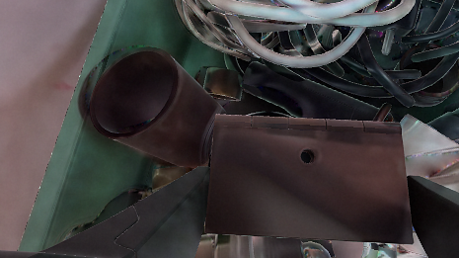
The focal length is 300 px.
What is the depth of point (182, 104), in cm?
13.7
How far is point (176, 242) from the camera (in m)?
0.072
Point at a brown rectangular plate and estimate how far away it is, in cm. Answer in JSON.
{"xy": [270, 190], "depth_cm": 10.0}
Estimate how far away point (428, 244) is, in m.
0.087
